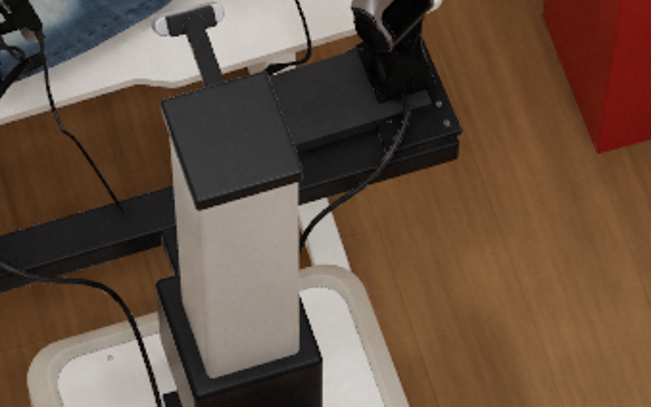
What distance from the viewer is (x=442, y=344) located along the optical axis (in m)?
5.282

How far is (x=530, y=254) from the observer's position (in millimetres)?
5353

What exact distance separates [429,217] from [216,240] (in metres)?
1.458

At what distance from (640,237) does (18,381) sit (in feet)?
3.250

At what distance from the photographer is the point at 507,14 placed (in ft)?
18.203

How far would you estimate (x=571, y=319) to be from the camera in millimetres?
5302

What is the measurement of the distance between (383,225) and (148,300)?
0.385m

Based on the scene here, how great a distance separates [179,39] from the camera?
4679 mm

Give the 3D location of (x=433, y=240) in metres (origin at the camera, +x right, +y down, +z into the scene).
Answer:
(0.167, 0.058, 5.363)

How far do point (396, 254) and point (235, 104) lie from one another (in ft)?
4.858

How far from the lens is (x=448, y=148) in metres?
4.506

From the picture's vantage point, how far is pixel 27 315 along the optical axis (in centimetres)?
530.0

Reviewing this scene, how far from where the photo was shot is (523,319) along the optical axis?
530.2 centimetres

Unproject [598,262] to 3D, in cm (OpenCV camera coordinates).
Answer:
(42.2, 9.1, 534.7)

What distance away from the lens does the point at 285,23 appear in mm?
4691

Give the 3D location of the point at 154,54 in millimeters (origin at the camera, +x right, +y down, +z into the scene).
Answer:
(-232, -202, 4668)

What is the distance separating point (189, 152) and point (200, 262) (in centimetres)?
18.2
